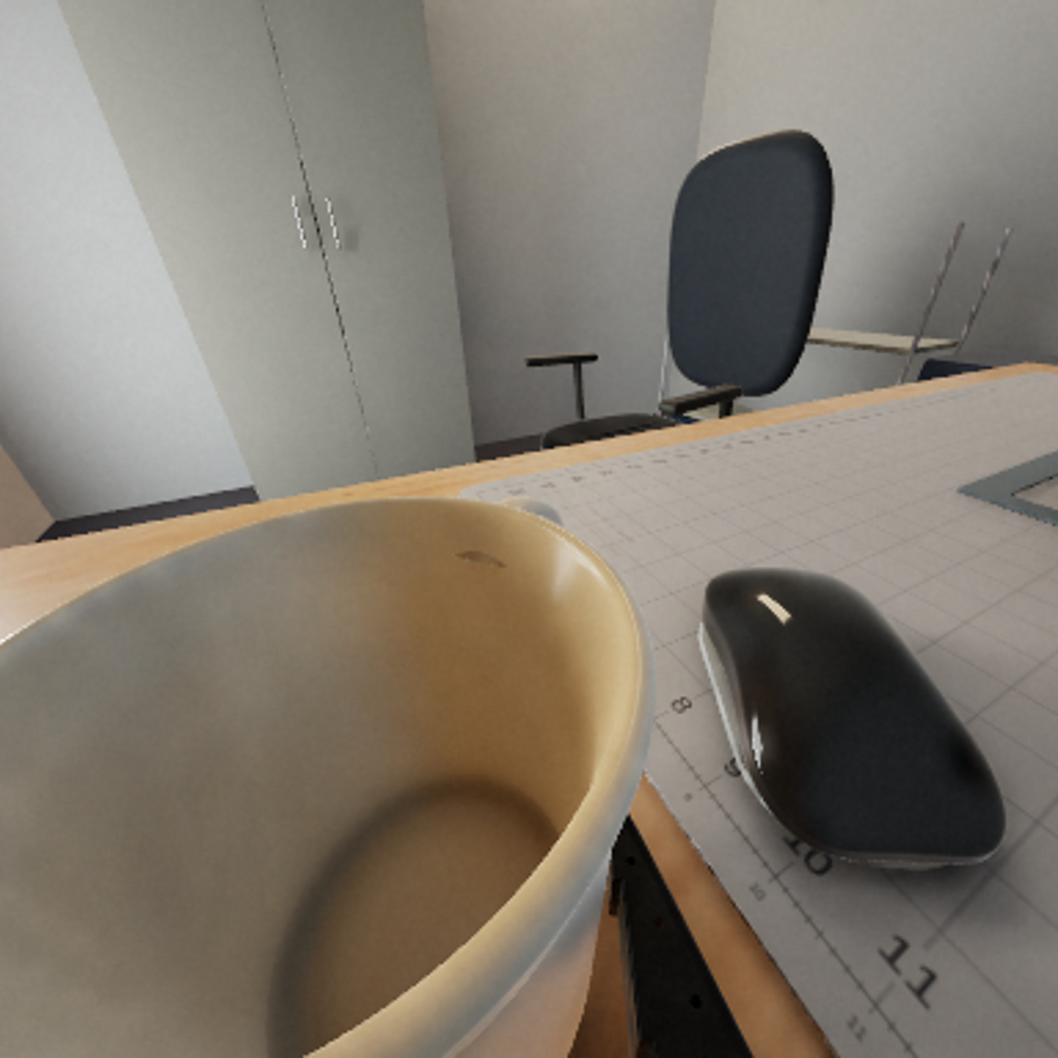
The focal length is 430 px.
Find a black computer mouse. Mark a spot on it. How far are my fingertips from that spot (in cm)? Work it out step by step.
Where the fingertips would meet: at (524, 790), depth: about 9.9 cm
Black computer mouse: at (827, 657), depth: about 12.8 cm
Ahead = object depth - fingertip depth = 12.8 - 9.9 = 2.9 cm
Right of the fingertips: about 8.8 cm
Down from the fingertips: about -2.2 cm
Total distance = sqrt(ahead^2 + right^2 + down^2) = sqrt(2.9^2 + 8.8^2 + (-2.2)^2) = 9.5 cm
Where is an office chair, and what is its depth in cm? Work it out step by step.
Pixel: (759, 260)
Edges: (740, 396), (757, 135)
Size in the image = sqrt((757 - 740)^2 + (396 - 135)^2) = 262 px
Real size: about 64.0 cm
Depth = focal length * real size / size in the image = 430 * 64.0 / 262 = 105.0 cm
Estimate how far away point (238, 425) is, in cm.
156.4
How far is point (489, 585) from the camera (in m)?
0.088
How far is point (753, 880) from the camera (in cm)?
10.9
